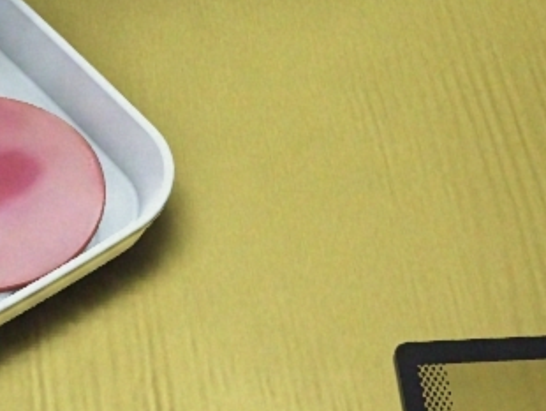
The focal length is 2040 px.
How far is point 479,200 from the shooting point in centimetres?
67.0

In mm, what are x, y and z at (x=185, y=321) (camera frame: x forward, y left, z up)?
(624, 27, -36)

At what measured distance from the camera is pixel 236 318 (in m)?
0.627

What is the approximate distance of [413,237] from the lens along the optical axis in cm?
65.6

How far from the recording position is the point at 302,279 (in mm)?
640

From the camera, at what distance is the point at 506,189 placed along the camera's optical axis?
67.4cm

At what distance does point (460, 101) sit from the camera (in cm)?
69.8

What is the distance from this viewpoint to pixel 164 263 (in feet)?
2.094

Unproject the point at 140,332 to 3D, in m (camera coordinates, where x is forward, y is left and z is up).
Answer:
(0.620, 0.040, -0.039)

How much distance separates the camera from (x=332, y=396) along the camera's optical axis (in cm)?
61.2

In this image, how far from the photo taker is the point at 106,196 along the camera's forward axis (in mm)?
649
